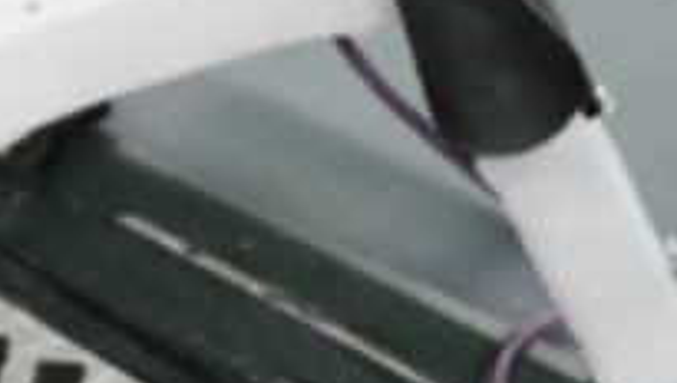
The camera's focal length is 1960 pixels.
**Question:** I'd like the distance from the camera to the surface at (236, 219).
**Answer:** Around 127.0cm.

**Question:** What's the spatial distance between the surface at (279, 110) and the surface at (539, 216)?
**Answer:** Around 54.5cm, point to point.

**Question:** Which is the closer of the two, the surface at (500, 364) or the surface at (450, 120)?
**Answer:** That would be the surface at (450, 120).

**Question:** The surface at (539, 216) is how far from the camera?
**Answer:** The depth is 83.9cm.

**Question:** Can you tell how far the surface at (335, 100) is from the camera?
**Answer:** 137.2cm from the camera.

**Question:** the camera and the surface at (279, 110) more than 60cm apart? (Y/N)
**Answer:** Y

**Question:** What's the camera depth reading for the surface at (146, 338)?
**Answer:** Looks like 118.6cm.

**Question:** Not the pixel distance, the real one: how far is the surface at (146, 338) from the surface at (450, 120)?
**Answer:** roughly 46.2cm

